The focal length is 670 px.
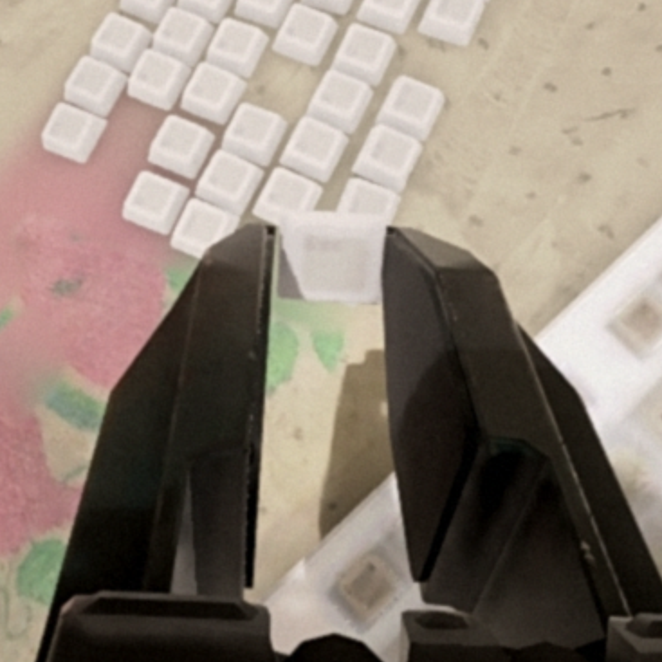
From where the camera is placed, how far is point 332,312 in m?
0.188

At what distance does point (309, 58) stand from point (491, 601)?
0.572 ft

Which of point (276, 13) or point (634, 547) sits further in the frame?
point (276, 13)

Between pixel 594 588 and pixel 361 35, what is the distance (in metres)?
0.183

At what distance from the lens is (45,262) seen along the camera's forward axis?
198mm

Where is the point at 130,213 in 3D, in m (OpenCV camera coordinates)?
(-0.060, -0.035, 0.193)

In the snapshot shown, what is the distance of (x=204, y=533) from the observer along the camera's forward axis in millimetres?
65

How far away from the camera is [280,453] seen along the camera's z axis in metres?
0.181

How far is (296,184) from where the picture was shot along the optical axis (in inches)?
7.46

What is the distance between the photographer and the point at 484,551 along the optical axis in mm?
70

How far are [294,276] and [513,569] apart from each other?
55 millimetres

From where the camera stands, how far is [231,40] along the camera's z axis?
20.1 cm

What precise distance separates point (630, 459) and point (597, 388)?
0.056 feet

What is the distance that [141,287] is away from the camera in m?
0.194

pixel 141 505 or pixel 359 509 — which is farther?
pixel 359 509

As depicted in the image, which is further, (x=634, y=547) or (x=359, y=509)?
(x=359, y=509)

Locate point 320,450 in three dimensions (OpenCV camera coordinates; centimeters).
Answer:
(-0.4, 3.1, 18.0)

